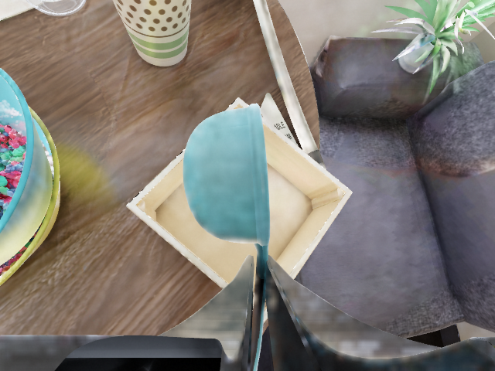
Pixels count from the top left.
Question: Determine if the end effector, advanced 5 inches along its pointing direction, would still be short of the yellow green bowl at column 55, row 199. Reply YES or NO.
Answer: NO

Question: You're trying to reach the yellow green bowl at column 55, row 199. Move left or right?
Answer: For the yellow green bowl at column 55, row 199, it's left.

